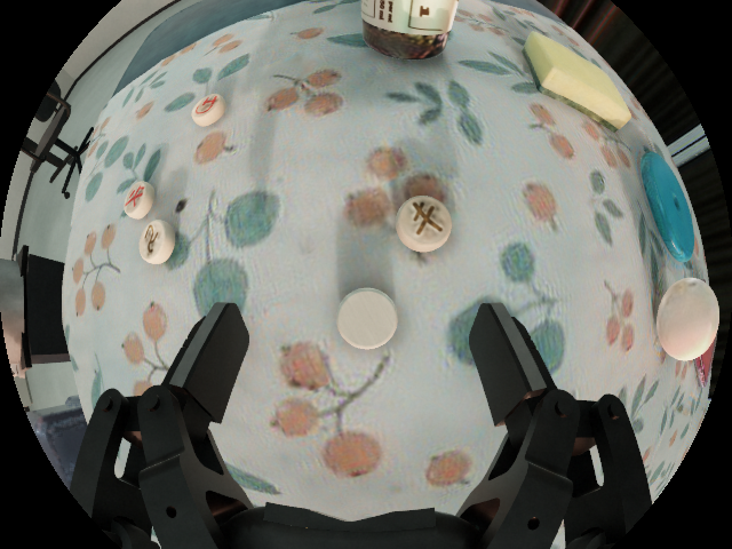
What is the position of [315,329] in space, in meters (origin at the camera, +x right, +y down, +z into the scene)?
(-0.022, 0.024, 0.105)

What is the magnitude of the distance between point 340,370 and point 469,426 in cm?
6.7

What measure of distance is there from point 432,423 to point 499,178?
0.417 feet

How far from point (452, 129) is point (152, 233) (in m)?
0.175

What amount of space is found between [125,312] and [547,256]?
24.6cm

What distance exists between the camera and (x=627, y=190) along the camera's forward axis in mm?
119

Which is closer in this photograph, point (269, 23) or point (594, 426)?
point (594, 426)

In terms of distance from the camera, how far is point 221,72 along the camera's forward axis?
133 millimetres

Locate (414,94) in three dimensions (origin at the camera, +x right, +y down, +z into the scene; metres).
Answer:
(0.030, -0.110, 0.126)

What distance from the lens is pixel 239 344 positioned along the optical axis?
0.266 ft

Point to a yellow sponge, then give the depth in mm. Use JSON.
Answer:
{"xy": [539, 54], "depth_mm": 114}

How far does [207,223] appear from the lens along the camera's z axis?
11.2 centimetres

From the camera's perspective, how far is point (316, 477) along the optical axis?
94mm

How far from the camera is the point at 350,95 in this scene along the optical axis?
0.410 ft

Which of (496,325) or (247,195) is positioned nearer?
(496,325)

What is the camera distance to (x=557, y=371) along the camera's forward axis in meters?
0.101

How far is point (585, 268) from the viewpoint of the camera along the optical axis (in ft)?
0.358

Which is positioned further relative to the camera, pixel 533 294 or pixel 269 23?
pixel 269 23
